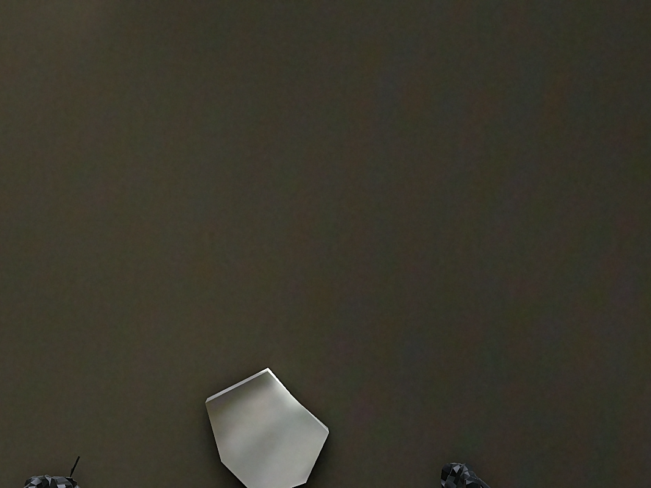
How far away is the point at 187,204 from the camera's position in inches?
4.53

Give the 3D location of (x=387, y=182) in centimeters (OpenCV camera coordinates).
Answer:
(0.9, -0.9, 11.6)

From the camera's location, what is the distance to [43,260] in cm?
11.5

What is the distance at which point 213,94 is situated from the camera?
4.52 inches

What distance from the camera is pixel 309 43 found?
0.378ft

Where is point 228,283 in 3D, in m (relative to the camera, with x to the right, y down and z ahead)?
(-0.015, 0.006, 0.116)

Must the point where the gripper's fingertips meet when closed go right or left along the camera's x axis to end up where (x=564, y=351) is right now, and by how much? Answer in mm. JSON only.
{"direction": "right", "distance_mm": 45}

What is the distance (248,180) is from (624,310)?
61 mm

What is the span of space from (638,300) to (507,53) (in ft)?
0.140

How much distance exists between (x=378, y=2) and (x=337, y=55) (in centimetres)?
1.0

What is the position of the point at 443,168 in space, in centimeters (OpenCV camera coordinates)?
(1.8, -1.2, 11.6)

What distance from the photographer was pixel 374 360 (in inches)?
4.59

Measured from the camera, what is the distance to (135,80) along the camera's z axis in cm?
11.5

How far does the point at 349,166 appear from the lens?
0.116 metres

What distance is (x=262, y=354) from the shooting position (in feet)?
0.381

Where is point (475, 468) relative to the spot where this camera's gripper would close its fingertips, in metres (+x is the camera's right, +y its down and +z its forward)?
(0.031, 0.000, 0.019)

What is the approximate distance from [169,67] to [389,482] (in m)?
0.071

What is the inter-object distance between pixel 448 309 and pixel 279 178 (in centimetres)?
3.3

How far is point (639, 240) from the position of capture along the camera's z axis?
117 millimetres

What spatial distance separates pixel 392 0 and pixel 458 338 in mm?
52

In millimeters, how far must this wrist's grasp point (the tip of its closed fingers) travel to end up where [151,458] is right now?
25
